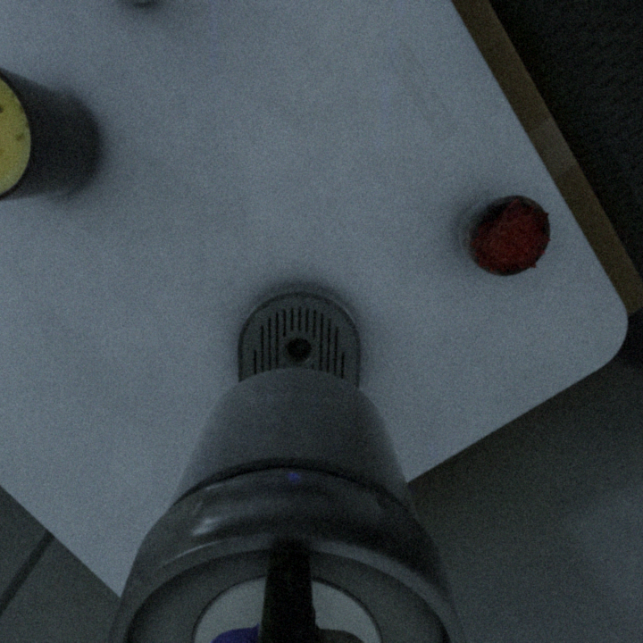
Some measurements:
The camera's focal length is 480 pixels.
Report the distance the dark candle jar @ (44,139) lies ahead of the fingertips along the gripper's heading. 7.8 inches
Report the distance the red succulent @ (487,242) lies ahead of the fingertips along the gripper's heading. 9.3 inches
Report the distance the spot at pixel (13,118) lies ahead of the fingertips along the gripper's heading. 7.6 inches
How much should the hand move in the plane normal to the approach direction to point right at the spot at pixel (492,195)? right 6.6 inches; up 5.8 inches
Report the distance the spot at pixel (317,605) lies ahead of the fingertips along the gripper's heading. 0.4 inches
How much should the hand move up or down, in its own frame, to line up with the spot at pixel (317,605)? down 0.6 inches
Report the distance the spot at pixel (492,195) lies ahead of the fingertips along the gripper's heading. 11.4 inches
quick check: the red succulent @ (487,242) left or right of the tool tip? right
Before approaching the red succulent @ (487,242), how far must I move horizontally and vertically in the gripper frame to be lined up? right 5.7 inches; up 4.1 inches
